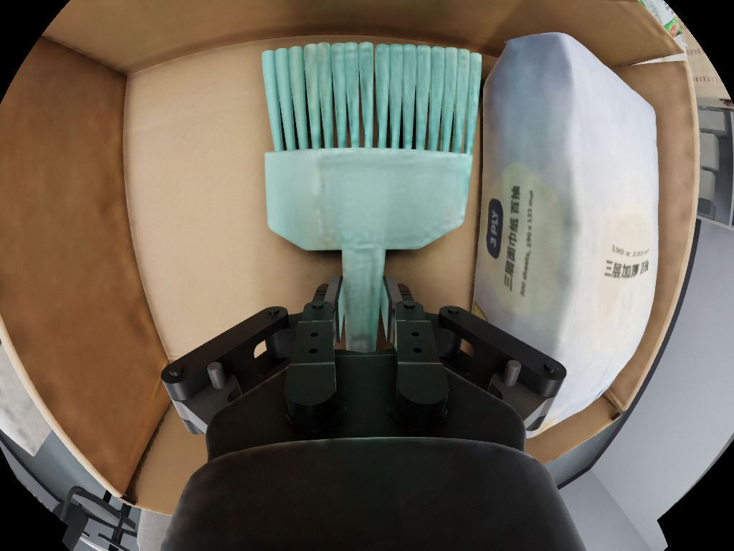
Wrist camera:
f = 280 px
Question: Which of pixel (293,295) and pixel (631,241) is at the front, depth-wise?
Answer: Pixel (631,241)

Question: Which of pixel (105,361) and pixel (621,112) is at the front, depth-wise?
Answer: Pixel (621,112)

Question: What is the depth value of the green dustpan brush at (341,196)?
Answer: 136 millimetres

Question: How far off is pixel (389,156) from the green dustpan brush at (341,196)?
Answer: 31 millimetres

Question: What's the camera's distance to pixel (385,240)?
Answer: 144 millimetres

